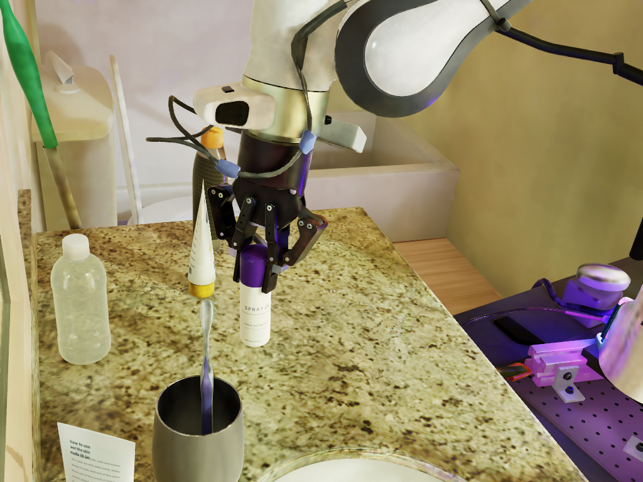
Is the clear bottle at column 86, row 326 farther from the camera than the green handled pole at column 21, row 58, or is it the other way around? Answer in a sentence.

It would be the green handled pole.

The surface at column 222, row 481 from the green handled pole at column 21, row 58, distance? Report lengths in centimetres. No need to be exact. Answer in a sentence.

I'd say 63 cm.

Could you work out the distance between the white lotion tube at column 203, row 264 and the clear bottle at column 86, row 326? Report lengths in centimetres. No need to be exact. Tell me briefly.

Roughly 19 cm in a straight line.

